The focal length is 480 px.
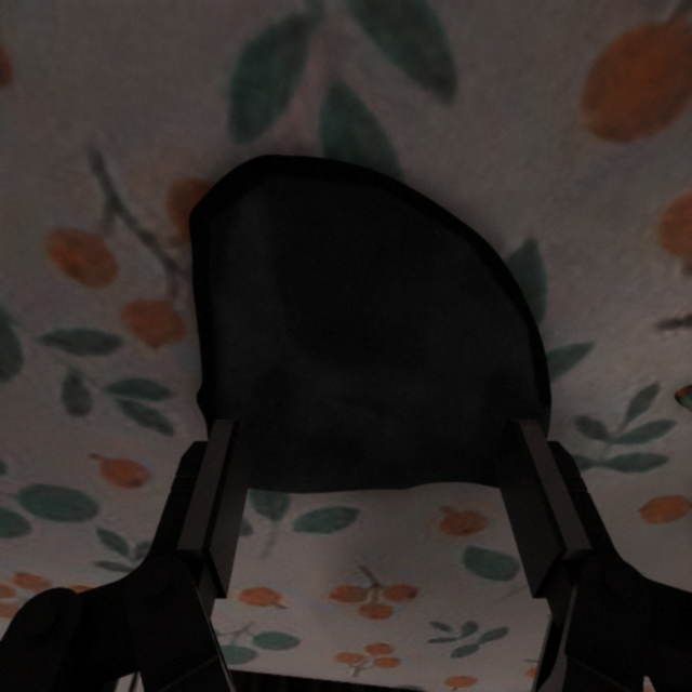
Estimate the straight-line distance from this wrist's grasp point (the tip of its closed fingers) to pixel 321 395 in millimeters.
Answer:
49

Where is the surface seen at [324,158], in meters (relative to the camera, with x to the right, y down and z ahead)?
(-0.006, -0.049, 0.125)

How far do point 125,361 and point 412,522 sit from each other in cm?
15.2

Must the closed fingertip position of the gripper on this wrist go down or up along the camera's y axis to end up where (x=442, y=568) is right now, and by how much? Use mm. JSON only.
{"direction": "down", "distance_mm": 96}

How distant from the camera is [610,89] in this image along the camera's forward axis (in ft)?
0.393

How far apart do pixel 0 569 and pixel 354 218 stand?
11.05 inches

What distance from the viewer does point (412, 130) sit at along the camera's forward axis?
0.126 metres

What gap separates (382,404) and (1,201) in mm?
136

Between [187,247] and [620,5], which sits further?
[187,247]

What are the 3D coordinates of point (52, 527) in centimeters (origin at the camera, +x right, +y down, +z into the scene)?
(-14.6, 9.0, 23.8)

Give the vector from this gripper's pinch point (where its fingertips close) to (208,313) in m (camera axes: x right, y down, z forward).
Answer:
(-0.051, -0.036, 0.020)

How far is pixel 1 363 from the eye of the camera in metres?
0.174

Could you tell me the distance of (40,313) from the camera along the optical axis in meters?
0.160

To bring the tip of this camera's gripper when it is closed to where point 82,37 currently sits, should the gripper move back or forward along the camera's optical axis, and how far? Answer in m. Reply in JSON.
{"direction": "back", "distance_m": 0.019}

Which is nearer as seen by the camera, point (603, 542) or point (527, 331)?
point (603, 542)

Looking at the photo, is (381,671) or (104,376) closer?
(104,376)

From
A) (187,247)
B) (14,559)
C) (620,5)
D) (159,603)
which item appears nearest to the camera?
(159,603)

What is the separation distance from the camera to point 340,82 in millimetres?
119

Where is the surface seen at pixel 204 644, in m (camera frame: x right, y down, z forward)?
(-0.024, 0.051, 0.081)

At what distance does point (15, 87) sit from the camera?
4.70 inches

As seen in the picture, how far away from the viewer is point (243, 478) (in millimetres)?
127

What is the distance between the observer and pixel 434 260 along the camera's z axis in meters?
0.138

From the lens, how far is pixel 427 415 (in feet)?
0.579

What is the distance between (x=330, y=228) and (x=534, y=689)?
4.57 inches

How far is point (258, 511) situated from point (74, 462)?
85 millimetres

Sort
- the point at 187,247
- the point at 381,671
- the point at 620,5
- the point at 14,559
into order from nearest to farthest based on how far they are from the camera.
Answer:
the point at 620,5
the point at 187,247
the point at 14,559
the point at 381,671

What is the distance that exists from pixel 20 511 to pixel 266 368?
0.529ft
